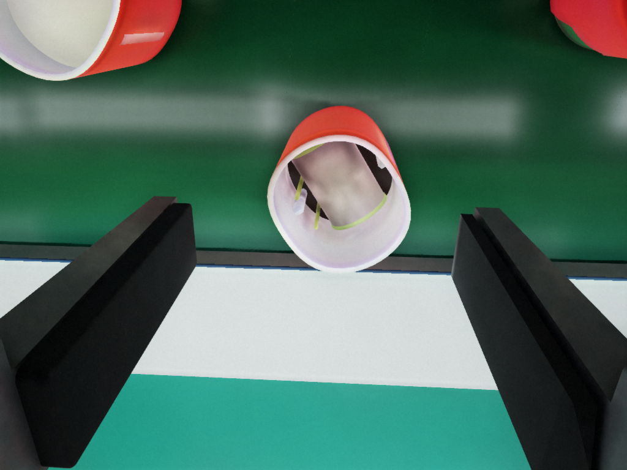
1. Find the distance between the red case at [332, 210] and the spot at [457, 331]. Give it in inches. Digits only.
2.2
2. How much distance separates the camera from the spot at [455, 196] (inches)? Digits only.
5.2
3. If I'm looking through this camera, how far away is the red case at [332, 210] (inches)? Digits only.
4.6
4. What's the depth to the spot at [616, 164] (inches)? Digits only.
5.0
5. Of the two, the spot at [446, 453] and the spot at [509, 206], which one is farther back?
spot at [446, 453]
